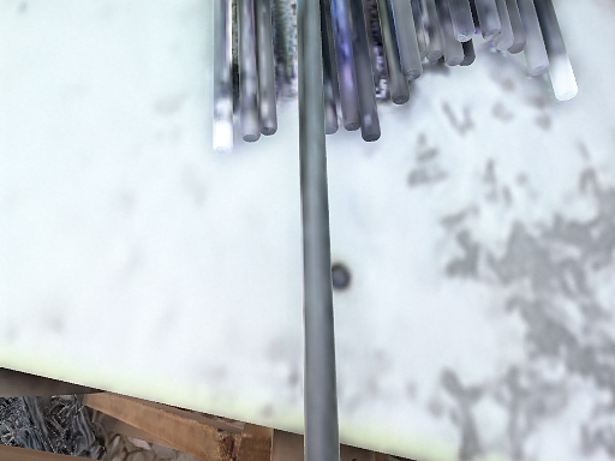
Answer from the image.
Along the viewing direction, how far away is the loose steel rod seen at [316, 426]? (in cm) Around 8.0 cm.
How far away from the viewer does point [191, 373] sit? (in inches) 5.0 in, roughly.
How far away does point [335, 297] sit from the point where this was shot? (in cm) Its depth is about 13.4 cm.
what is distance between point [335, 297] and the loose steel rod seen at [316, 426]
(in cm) approx 5.7 cm
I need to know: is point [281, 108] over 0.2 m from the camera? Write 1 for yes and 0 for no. 0
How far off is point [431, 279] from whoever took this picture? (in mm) Looks like 136 mm.
